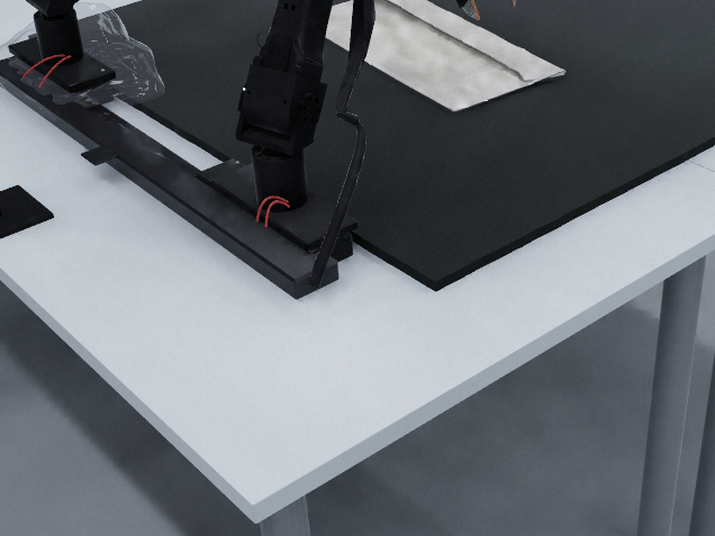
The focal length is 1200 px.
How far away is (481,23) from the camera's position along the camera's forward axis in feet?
6.329

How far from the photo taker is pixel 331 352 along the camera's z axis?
125.7 cm

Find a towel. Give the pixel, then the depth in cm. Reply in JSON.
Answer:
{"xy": [412, 23], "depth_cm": 193.1}

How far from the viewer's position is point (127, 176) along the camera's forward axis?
158.5 centimetres

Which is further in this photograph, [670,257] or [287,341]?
[670,257]

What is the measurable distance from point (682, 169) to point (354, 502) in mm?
882

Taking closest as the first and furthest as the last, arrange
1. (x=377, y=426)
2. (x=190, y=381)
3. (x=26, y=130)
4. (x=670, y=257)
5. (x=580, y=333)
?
(x=377, y=426) → (x=190, y=381) → (x=670, y=257) → (x=26, y=130) → (x=580, y=333)

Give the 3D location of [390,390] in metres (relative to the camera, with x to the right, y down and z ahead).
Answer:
(0.033, 0.123, 1.199)

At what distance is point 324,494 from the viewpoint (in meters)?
2.108

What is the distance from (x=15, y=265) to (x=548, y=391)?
1.186 meters

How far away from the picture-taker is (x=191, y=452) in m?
1.151

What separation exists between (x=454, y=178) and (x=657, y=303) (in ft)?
3.740

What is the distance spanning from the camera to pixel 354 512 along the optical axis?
2.066 meters

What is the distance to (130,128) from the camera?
165.0 cm

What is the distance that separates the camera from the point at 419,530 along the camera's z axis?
202.0 centimetres

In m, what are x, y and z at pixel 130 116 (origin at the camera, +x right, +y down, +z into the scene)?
(-0.325, -0.217, 1.751)

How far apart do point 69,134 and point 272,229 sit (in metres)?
0.437

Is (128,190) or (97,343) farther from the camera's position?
(128,190)
